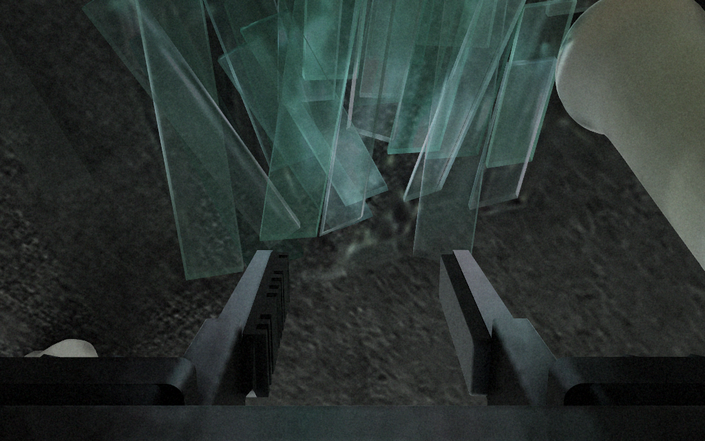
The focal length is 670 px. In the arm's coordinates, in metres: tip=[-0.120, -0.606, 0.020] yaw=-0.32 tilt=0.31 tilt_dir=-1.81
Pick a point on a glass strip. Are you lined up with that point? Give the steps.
Glass strip: pixel (472, 50)
Where the gripper would land: (351, 84)
Offset right in the image ≈ 0.045 m
Offset up in the image ≈ 0.011 m
Image right, in the arm's axes = (cos(yaw), sin(yaw)) = (cos(-0.32), sin(-0.32)) = (0.949, -0.315)
Image up, in the arm's axes = (-sin(yaw), cos(yaw)) = (0.315, 0.949)
Move = offset right * image right + offset up * image up = 0.045 * (0.949, -0.315) + 0.011 * (0.315, 0.949) = (0.046, -0.004) m
Target = tip + move = (-0.120, -0.606) + (0.046, -0.004) = (-0.074, -0.610) m
Distance to move = sqrt(0.046^2 + (-0.004)^2) = 0.046 m
Lined up (within 0.02 m)? 0.046 >= 0.02, so no
